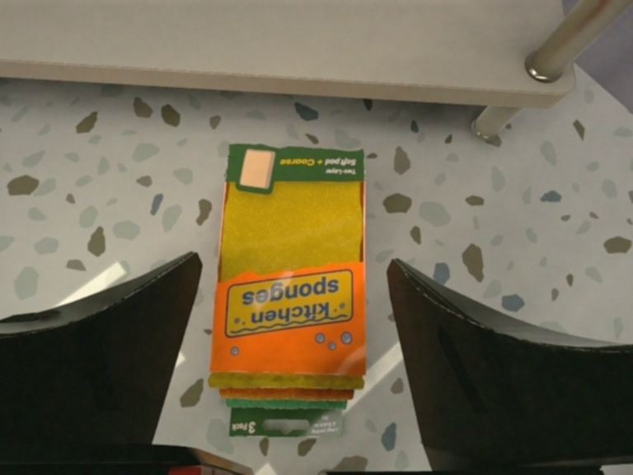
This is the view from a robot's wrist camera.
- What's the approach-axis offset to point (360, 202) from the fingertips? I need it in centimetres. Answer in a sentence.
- The approach depth from the fingertips to point (360, 202) is about 3.6 centimetres.
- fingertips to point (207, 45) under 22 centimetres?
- yes
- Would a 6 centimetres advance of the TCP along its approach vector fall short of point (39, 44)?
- yes
